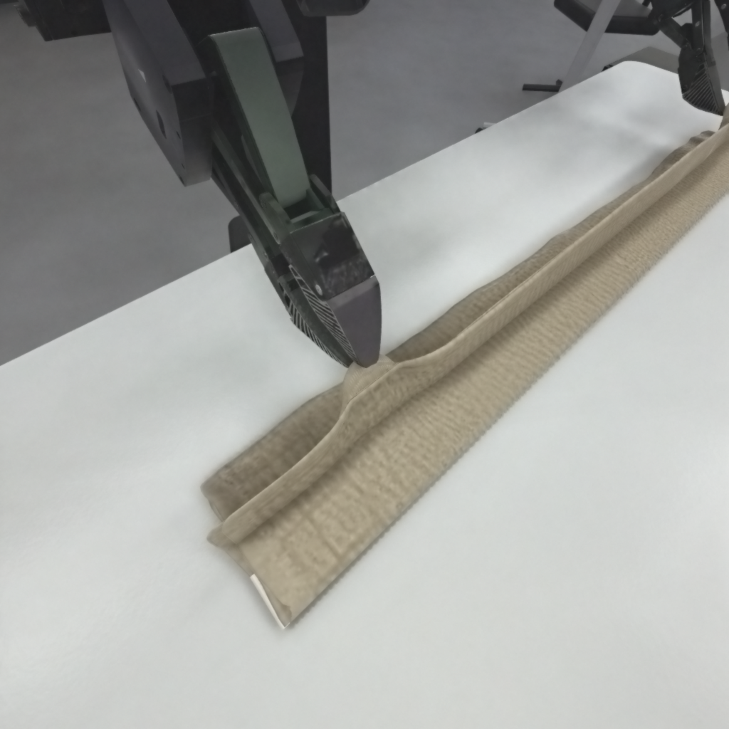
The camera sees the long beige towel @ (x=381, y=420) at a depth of 210 mm.
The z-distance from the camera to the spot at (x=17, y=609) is 162 mm.
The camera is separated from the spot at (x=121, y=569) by 173 mm.
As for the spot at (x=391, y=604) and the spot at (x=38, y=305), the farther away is the spot at (x=38, y=305).
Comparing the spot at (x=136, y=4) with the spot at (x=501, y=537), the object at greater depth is the spot at (x=501, y=537).
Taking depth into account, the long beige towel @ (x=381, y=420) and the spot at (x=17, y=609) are 209 mm apart.
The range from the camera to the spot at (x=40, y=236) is 1342 mm.
